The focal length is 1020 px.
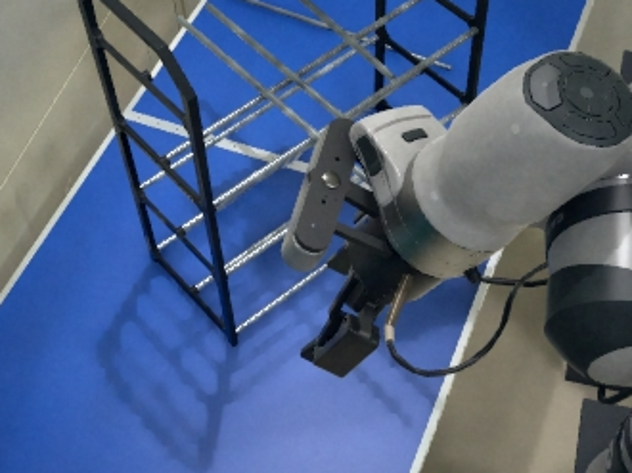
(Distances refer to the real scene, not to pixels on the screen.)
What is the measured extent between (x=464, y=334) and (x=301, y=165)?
35.0 centimetres

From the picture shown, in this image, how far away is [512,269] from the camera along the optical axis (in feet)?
7.36

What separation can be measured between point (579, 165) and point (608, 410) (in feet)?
2.35

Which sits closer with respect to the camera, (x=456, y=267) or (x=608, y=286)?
(x=608, y=286)

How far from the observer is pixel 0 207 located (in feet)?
4.98

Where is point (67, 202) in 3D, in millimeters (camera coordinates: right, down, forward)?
(-351, -49, 1447)

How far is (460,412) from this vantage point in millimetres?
2050

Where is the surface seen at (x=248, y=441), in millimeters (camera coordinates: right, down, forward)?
(-82, 246, 1231)

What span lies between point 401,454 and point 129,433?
329 mm

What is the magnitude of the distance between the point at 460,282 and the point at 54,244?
1.820 feet

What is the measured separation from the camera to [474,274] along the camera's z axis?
2.346 ft

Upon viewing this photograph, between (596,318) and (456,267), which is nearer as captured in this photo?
(596,318)

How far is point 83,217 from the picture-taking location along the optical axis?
1431 mm

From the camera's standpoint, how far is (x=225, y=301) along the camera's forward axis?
121.4 centimetres

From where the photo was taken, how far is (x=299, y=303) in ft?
4.39

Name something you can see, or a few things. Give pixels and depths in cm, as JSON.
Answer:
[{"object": "black rack", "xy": [207, 211], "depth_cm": 106.8}]

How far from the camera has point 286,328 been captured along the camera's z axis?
4.324ft

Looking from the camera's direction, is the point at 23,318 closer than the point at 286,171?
Yes
